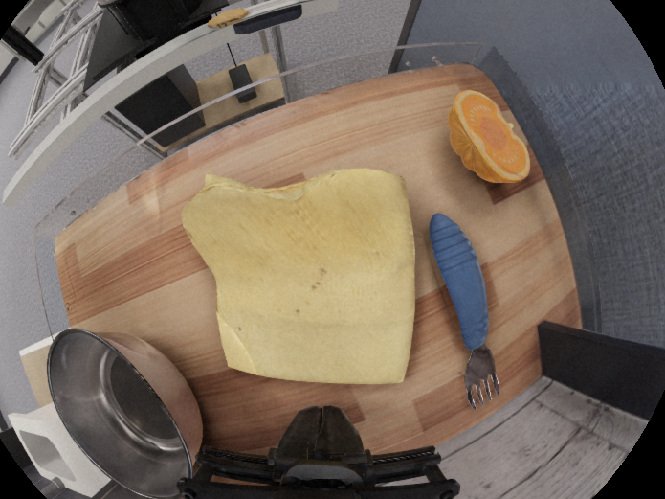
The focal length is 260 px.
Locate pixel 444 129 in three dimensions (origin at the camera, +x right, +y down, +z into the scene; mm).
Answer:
(75, -78, 148)

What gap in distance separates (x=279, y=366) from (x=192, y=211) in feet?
0.290

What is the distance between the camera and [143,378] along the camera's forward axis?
0.279 ft

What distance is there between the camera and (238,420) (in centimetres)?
13.0

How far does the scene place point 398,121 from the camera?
14.7 cm

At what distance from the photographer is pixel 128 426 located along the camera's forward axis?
0.122 m

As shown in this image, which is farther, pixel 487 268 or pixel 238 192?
pixel 487 268

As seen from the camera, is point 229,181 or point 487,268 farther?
point 487,268

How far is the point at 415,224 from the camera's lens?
0.469ft

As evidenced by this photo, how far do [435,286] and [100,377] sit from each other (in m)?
0.246

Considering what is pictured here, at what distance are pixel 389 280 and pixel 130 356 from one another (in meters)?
0.140

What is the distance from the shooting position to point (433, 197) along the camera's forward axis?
144mm

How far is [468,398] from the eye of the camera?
13.6 cm

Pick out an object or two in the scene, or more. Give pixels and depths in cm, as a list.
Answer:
- orange toy food (467, 124): 11.4 cm
- yellow napkin (323, 271): 13.0 cm
- fork (444, 231): 13.0 cm
- metal bowl (105, 406): 11.8 cm

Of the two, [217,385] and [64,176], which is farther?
[64,176]

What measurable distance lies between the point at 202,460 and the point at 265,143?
0.167 m

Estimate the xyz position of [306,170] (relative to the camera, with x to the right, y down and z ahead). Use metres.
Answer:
(-0.015, -0.045, 0.142)

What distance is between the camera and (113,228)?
13.5 centimetres
